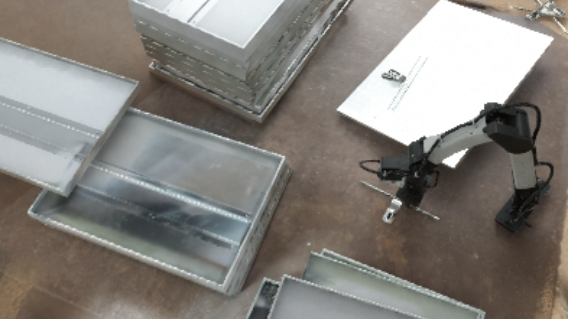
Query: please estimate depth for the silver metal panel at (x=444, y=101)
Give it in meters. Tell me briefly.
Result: Looks like 1.92 m.
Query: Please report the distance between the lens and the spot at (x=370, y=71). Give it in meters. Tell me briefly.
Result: The camera is 2.09 m from the spot at (x=370, y=71).
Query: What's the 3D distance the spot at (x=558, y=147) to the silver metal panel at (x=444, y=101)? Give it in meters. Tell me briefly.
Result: roughly 0.38 m
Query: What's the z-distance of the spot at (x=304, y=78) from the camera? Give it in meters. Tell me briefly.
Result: Close to 2.09 m.
